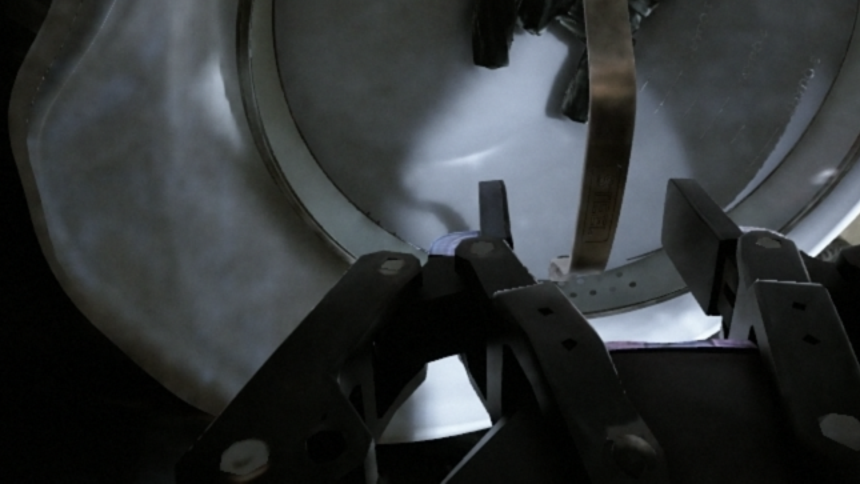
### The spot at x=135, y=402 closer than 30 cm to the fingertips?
Yes.

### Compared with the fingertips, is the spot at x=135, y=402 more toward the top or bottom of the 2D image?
Bottom.

